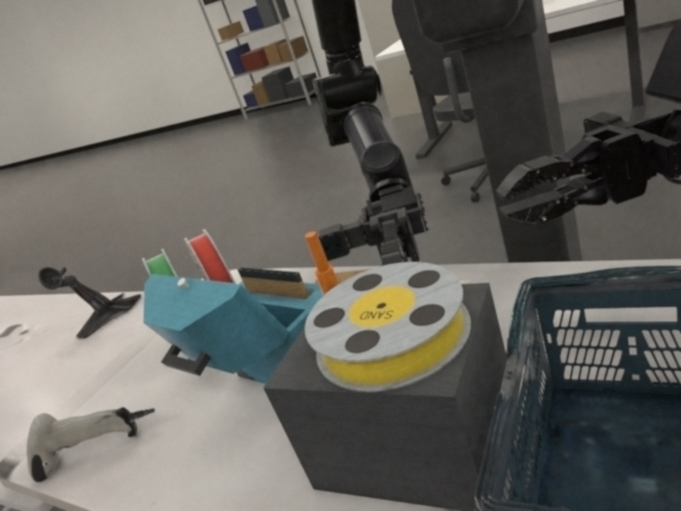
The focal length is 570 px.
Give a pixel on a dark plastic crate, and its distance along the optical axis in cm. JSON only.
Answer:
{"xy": [604, 442], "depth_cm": 59.6}

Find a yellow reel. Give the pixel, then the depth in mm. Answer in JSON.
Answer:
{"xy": [356, 318], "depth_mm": 586}

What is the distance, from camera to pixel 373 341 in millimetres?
541

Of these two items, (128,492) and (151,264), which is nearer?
(128,492)

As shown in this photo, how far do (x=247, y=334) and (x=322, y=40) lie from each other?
67.2 cm

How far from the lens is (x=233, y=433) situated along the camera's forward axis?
31.78 inches

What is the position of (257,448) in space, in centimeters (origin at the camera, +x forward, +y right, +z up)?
(76.5, -11.2, -26.0)

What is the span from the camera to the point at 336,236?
900 millimetres

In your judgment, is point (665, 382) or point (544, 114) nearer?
point (665, 382)

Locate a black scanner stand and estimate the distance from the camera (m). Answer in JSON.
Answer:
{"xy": [102, 309], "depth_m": 1.386}

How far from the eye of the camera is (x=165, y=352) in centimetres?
107.4

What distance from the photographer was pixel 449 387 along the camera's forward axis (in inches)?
20.18

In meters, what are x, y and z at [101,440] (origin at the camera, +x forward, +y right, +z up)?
(0.895, -0.378, -0.292)

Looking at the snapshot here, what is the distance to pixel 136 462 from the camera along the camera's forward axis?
2.687ft

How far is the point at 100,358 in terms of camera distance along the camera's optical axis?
1231 mm

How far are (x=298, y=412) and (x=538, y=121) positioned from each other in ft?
2.876

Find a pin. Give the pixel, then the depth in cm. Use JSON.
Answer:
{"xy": [318, 259], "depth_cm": 68.3}

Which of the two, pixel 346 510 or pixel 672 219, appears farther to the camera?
pixel 672 219

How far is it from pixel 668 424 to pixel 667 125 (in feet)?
1.229

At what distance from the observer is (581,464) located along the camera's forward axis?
58.2cm

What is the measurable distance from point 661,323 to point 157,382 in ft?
2.567
